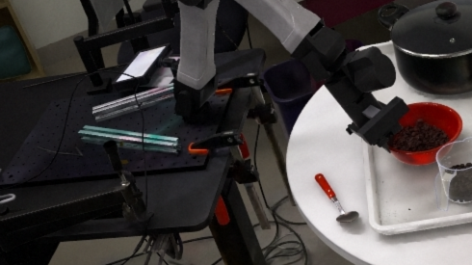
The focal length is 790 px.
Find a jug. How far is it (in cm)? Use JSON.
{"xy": [460, 182], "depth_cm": 136.1}
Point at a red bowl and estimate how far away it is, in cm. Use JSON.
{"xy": [440, 114], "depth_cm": 154.8}
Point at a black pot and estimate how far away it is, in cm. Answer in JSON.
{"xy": [454, 83], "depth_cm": 162.5}
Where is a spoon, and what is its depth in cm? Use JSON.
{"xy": [322, 180], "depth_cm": 152.6}
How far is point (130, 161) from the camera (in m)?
1.554
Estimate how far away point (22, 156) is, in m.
1.665
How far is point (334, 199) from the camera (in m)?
1.475
